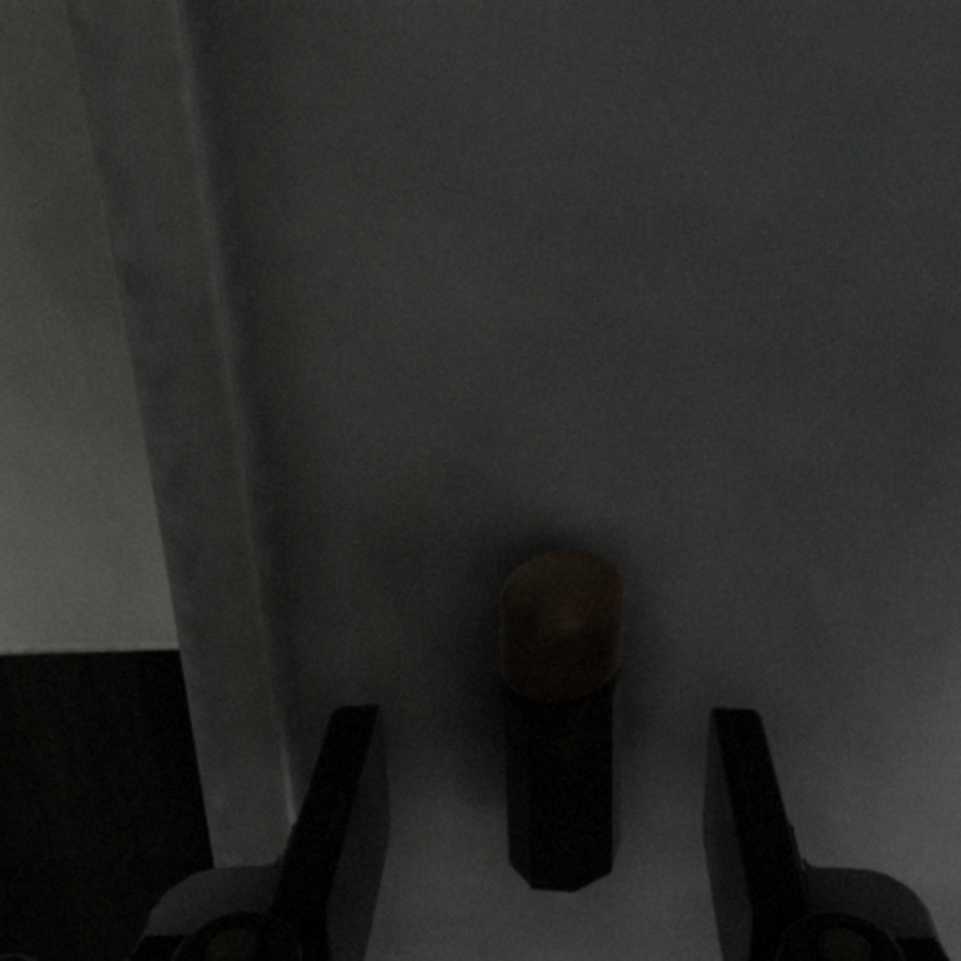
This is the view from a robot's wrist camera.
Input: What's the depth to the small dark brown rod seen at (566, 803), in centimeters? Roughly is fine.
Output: 15
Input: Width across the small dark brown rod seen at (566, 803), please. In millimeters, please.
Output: 15
